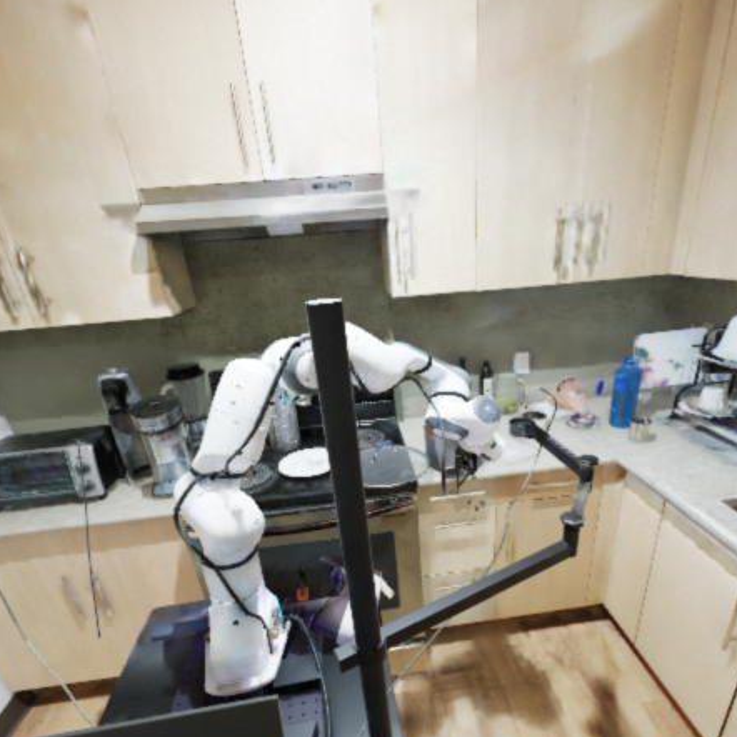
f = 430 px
Question: Which of these is closer to the viewer: the surface at 355,616 or the surface at 360,704?
Answer: the surface at 355,616

Question: So how far is the surface at 354,139 from the surface at 217,379? Write numbers in words.
Answer: one hundred one centimetres

Question: Given the surface at 217,379 and the surface at 310,127, return the one closer to the camera.
Answer: the surface at 310,127

